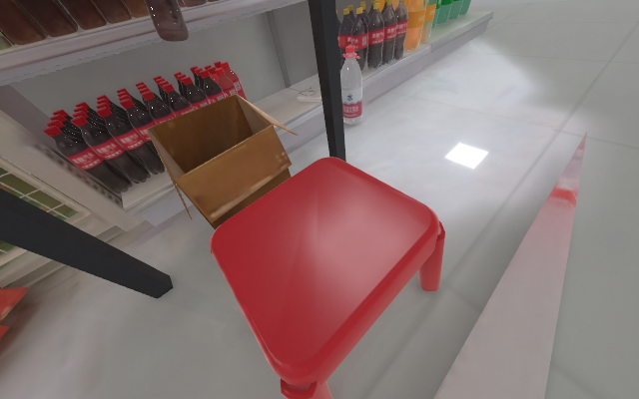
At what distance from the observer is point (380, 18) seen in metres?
0.952

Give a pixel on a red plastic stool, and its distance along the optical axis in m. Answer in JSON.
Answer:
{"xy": [312, 264], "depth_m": 0.252}

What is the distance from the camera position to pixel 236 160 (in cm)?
43.5

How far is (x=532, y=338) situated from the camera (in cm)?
34.3

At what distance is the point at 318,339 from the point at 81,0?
0.854 meters

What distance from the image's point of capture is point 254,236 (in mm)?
294

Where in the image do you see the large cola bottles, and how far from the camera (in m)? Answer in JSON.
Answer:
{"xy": [385, 41], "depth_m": 1.043}

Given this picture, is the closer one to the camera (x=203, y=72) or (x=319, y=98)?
(x=203, y=72)

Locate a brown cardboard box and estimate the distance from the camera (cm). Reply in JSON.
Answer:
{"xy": [215, 163], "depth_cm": 42.2}

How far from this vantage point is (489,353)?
1.098 feet

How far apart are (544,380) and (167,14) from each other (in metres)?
0.927

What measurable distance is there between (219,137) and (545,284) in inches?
34.37

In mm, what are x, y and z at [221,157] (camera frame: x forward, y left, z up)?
(427, 212, 91)

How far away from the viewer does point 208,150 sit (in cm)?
62.2

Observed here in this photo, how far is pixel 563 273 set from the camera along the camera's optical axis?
406mm

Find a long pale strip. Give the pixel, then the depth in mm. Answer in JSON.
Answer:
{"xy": [525, 332], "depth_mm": 348}

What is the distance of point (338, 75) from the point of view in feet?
1.855

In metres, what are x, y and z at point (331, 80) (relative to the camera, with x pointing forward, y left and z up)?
(0.558, -0.035, 0.336)

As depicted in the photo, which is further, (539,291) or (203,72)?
(203,72)

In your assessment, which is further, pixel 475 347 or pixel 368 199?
pixel 475 347

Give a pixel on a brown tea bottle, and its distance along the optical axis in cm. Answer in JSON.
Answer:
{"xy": [176, 25], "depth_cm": 39.7}

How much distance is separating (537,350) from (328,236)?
1.356 feet
